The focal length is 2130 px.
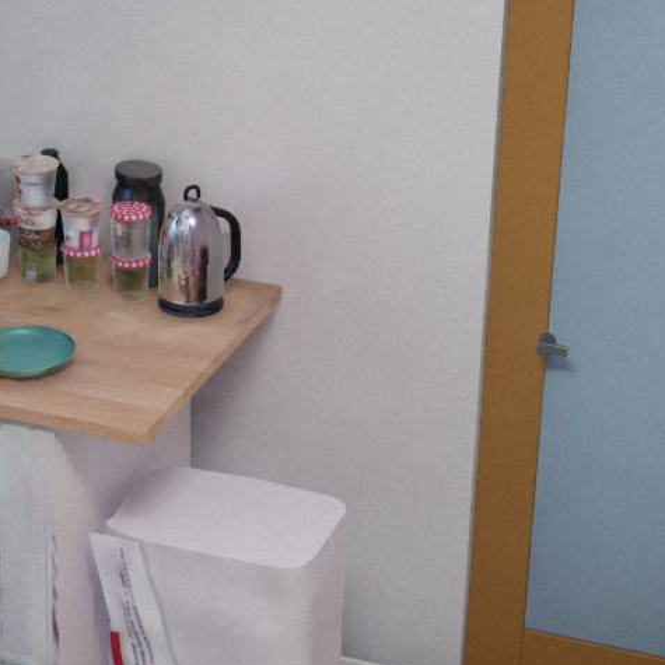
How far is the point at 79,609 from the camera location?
393.3cm

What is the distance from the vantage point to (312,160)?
404.0cm

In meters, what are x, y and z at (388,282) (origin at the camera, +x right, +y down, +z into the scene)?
(0.107, -0.097, 4.090)

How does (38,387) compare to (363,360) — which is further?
(363,360)

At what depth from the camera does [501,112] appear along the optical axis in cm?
391.0

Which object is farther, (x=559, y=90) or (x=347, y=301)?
(x=347, y=301)

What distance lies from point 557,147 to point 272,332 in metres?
0.708

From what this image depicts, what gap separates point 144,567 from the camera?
384.5cm

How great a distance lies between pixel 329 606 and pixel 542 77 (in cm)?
104.7

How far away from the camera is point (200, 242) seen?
13.011ft

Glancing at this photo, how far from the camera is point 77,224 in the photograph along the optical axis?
404.0cm

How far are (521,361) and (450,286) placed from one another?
0.208 m

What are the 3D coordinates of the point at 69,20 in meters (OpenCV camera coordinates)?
(-0.504, -0.599, 4.094)

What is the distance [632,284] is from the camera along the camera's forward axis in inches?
156.39

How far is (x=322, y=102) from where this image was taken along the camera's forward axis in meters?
3.985

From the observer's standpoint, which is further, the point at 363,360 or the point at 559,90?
the point at 363,360

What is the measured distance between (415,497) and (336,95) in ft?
2.753
